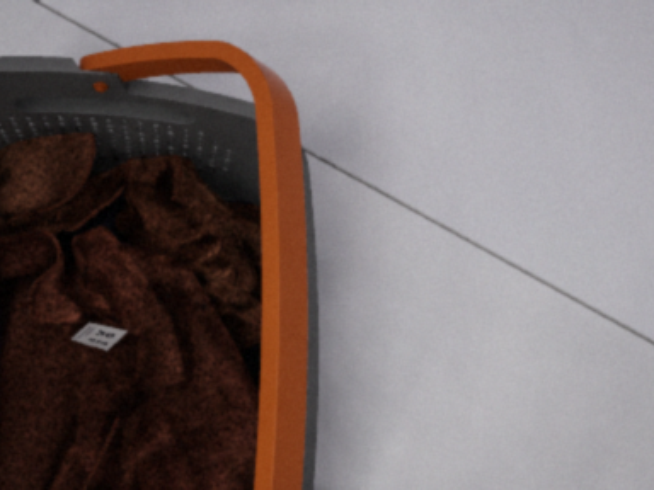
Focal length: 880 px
the spot at <360, 12> camera range = 76.0 centimeters.
measured distance the spot at <152, 213> to the spot at <360, 12> = 27.1 centimeters.
more remote of the spot at <649, 434> and the spot at <2, 400> = The spot at <649, 434>.
distance camera to the spot at <406, 140> = 74.3 centimeters.
